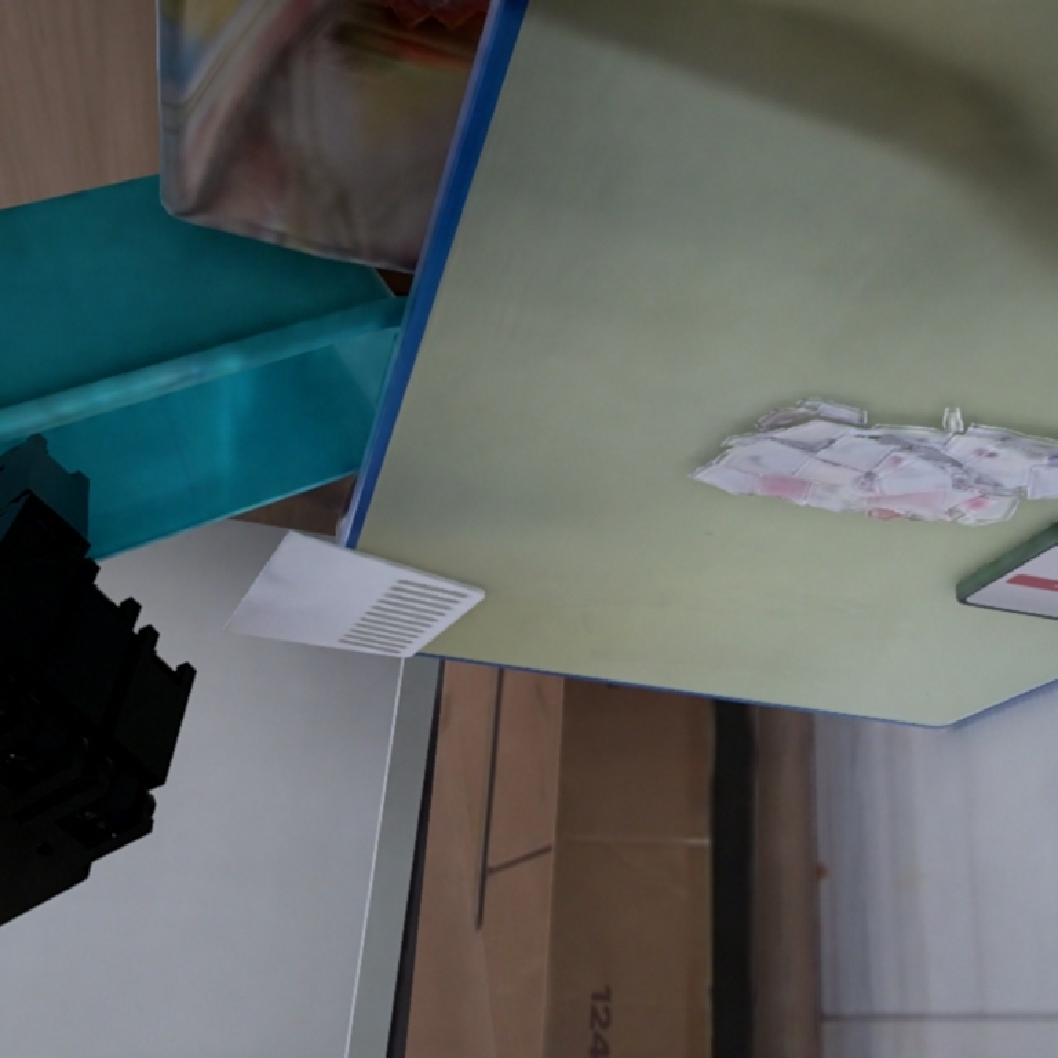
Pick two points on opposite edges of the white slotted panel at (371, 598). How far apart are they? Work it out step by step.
Actual size ≈ 12.2 cm
Edge pixels: (255, 581), (465, 612)
Apparent size = sqrt((465 - 255)^2 + (612 - 581)^2) = 212 px
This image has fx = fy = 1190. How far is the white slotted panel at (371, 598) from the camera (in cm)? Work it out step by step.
Distance = focal length * actual size / apparent size = 1190 * 12.2 / 212 = 68.5 cm
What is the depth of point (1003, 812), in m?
0.773
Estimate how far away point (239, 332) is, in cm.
45.4
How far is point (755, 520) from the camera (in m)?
0.561
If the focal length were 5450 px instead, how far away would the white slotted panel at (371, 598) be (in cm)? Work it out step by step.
Distance = focal length * actual size / apparent size = 5450 * 12.2 / 212 = 313.6 cm
